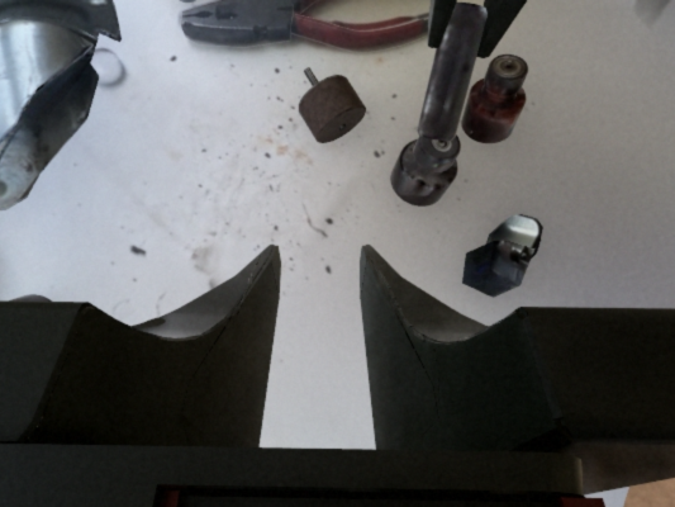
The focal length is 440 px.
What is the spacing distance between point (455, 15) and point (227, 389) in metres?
0.12

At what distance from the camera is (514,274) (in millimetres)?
260

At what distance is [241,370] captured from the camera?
0.314 feet

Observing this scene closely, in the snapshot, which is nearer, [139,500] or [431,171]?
[139,500]

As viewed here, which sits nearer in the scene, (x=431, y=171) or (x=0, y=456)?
(x=0, y=456)

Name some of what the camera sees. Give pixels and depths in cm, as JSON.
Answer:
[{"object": "angular metallic fitting", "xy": [494, 266], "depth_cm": 25.5}, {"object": "red handled pliers", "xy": [270, 25], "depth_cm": 29.0}, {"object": "dark grey pin", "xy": [459, 50], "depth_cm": 12.6}, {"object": "red-brown stepped cylinder", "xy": [492, 121], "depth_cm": 27.4}, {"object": "brown cylinder", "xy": [324, 98], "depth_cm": 25.9}]

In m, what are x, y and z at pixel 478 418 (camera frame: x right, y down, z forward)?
(0.014, 0.017, 0.046)

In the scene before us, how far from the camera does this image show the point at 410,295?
9.7cm

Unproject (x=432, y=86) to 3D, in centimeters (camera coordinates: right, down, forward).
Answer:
(2.9, -5.0, 13.2)

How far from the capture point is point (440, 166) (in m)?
0.25

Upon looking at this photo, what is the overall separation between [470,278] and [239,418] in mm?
196

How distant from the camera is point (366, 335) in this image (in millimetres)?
135

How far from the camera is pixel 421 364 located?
0.07 meters

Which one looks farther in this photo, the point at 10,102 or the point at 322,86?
the point at 322,86

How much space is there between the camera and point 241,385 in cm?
9.6

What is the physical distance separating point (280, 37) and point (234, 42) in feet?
0.10

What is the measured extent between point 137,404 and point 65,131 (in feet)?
0.82

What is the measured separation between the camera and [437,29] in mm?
123
